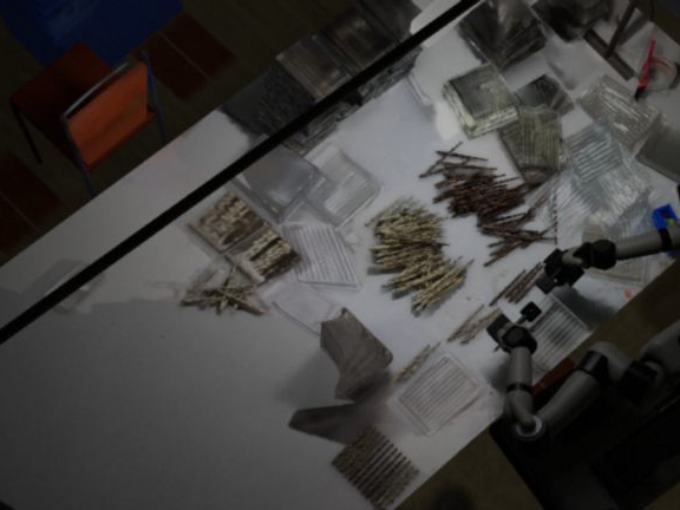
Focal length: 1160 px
**Question:** Which is nearer to the camera, would you say: the surface at (564, 419) or the filled case @ (235, 223)?
a: the surface at (564, 419) b: the filled case @ (235, 223)
**Answer:** a

**Question:** Kindly provide the distance between the empty clear tray @ (313, 267) and the filled case @ (235, 223).
a: 0.6 ft b: 0.4 ft c: 0.8 ft d: 0.3 ft
**Answer:** c

**Question:** From the viewpoint of this shot, is the surface at (612, 439) under 5.2 ft away?
a: No b: Yes
**Answer:** a

**Question:** whats closer to the camera the surface at (97, 269) or the surface at (472, 198)
a: the surface at (472, 198) b: the surface at (97, 269)
**Answer:** b

**Question:** How far away does the empty clear tray @ (313, 267) sit from the point where this was shot?
a: 10.8 ft b: 22.7 ft
**Answer:** a

**Question:** How far is it from the surface at (410, 0) over to the surface at (440, 92)?
a: 0.6 ft b: 0.3 ft c: 1.2 ft d: 2.2 ft
**Answer:** c

**Question:** Depth of the surface at (440, 92) from the viewer?
a: 6.9 ft b: 11.6 ft
**Answer:** b

**Question:** the depth at the surface at (605, 426)?
a: 23.5 ft b: 6.3 ft c: 45.4 ft d: 12.2 ft
**Answer:** d

